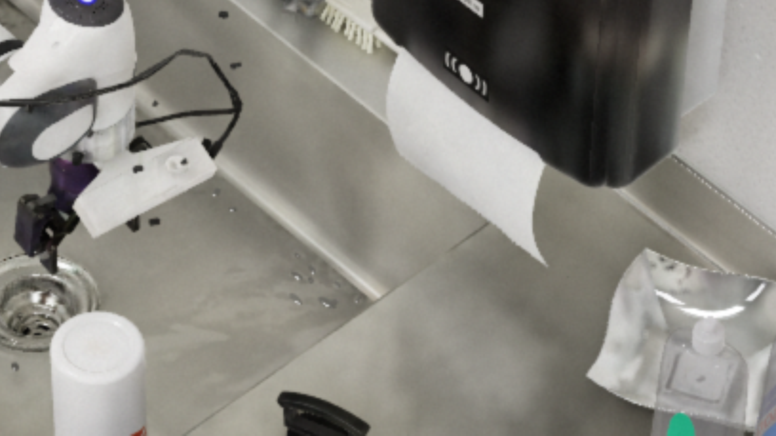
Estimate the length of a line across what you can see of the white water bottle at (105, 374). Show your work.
True size ≈ 9.1 cm
Edges: (51, 376), (146, 373)
Apparent size = √((146 - 51)² + (376 - 373)²) = 95 px
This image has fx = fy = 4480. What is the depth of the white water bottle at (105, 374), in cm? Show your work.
Depth = focal length · true size / apparent size = 4480 · 9.1 / 95 = 429.1 cm
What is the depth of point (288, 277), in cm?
464.9
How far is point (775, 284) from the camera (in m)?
4.228
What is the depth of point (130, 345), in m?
4.290
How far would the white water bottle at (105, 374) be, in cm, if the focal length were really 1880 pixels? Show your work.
Depth = focal length · true size / apparent size = 1880 · 9.1 / 95 = 180.1 cm
